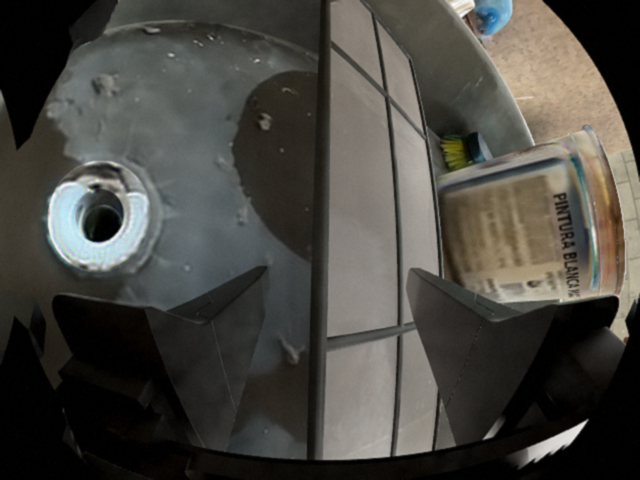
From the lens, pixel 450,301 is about 7.8 cm away.
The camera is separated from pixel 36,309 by 3.3 cm.
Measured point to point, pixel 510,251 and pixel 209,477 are 26.3 cm apart.
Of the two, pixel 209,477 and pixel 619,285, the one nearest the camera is pixel 209,477.
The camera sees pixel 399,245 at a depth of 15.0 cm.
